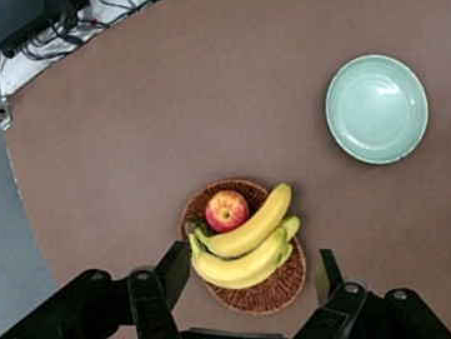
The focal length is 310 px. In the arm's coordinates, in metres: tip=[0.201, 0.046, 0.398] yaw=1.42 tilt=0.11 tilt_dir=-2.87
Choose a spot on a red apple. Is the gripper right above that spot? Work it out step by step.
Red apple: pixel (227, 210)
Spot straight below the gripper: (276, 174)
Error right in the image: about -0.077 m
Error up in the image: about -0.056 m
Image right, in the arm's axes = (cos(yaw), sin(yaw)) = (cos(1.42), sin(1.42)) = (0.150, 0.989)
Image up, in the arm's axes = (-sin(yaw), cos(yaw)) = (-0.989, 0.150)
Move = error right * image right + error up * image up = -0.077 * (0.150, 0.989) + (-0.056) * (-0.989, 0.150) = (0.044, -0.085) m
Goal = tip + move = (0.201, 0.046) + (0.044, -0.085) = (0.245, -0.039) m
Length of the move = sqrt(0.044^2 + (-0.085)^2) = 0.096 m
Lined up (within 0.02 m)? 0.096 >= 0.02, so no
